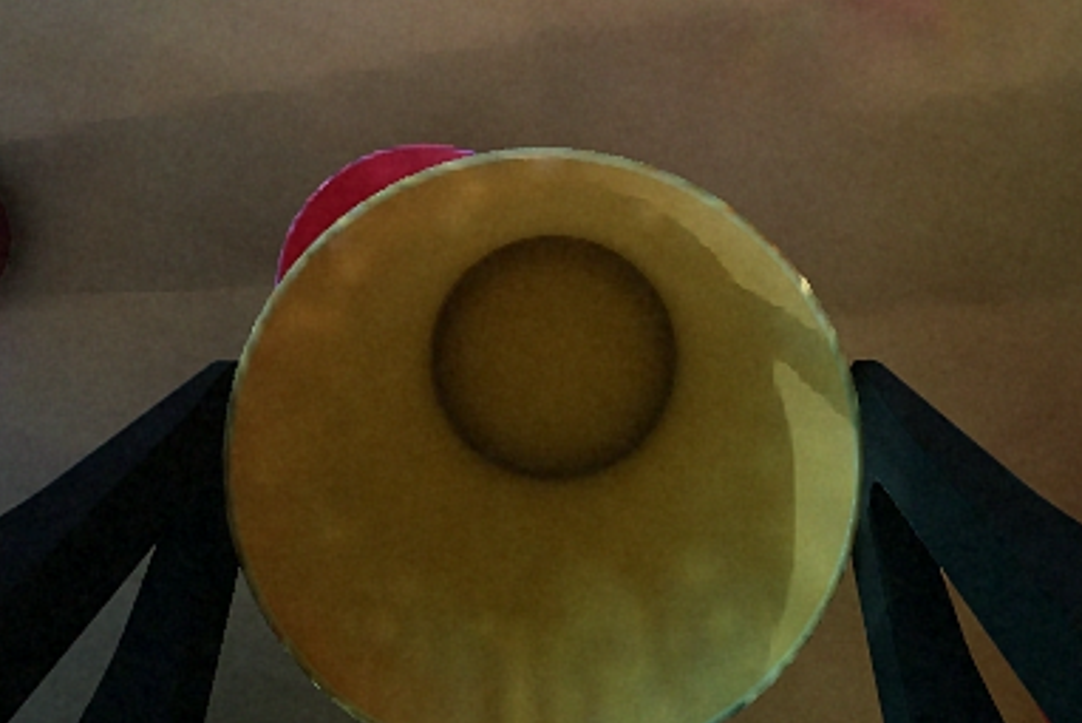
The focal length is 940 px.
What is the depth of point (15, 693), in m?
0.073
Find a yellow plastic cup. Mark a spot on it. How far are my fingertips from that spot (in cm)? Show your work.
Where the fingertips would meet: at (547, 395), depth ≈ 12.0 cm
Yellow plastic cup: at (567, 395), depth ≈ 19.3 cm
Forward = object depth - fingertip depth = 19.3 - 12.0 = 7.3 cm
Right of the fingertips ≈ 0.2 cm
Down from the fingertips ≈ 0.9 cm
Distance = sqrt(forward^2 + right^2 + down^2) = sqrt(7.3^2 + 0.2^2 + 0.9^2) = 7.4 cm
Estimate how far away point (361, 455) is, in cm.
15.0
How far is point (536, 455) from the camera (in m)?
0.194
